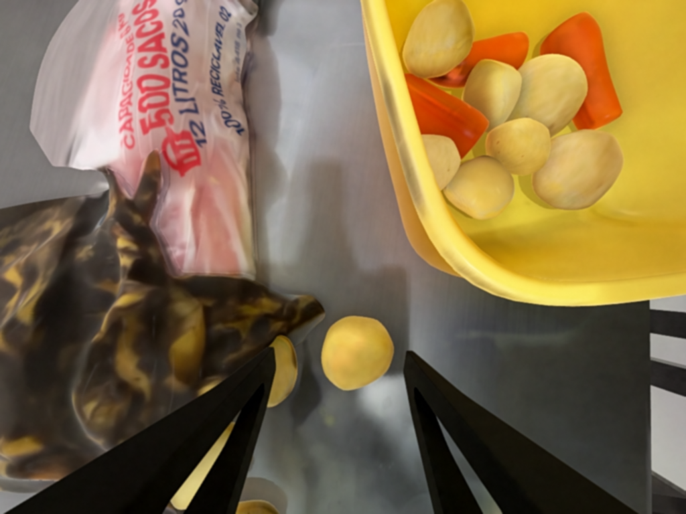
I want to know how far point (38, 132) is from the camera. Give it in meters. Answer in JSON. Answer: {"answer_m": 0.153}
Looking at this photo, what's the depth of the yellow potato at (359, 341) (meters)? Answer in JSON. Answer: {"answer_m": 0.118}
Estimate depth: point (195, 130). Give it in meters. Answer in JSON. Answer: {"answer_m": 0.129}
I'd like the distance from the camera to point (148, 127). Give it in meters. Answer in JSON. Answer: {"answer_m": 0.120}
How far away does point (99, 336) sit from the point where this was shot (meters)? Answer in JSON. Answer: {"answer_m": 0.103}
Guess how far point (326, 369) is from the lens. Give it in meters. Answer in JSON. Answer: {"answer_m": 0.123}
